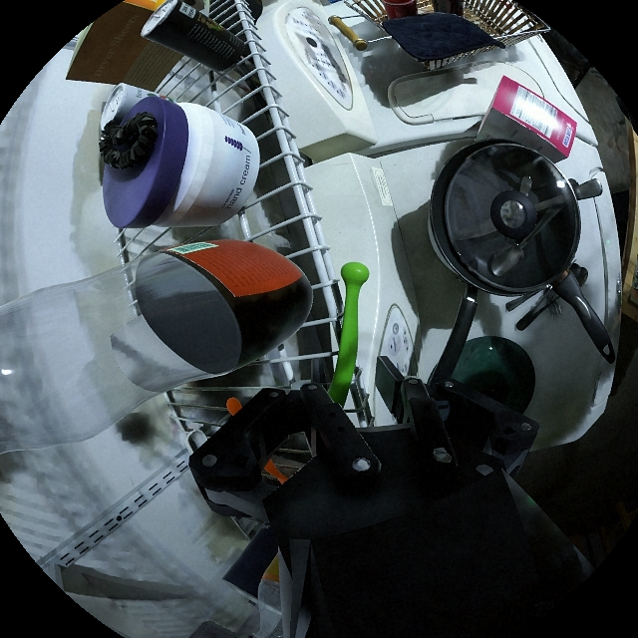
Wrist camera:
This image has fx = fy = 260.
Q: How far does the spot at pixel <361, 330> lie from the point of view of this shot? Use m. Round it.
A: 0.38 metres.
Q: How far does the plastic bottle at <58, 346> lie from the point of view of this shot? Use m. Round it.
A: 0.05 metres.
Q: How far does the purple lidded white jar at <216, 156> lie from the point of view of this shot? Use m. Round it.
A: 0.12 metres.
Q: How far does the glass lid at <503, 226> lie from the point of view of this shot? Use m. Round it.
A: 0.21 metres.
Q: How far does the dark blue cloth at <423, 46> lie from the point of view of this shot? Use m. Round it.
A: 0.21 metres.
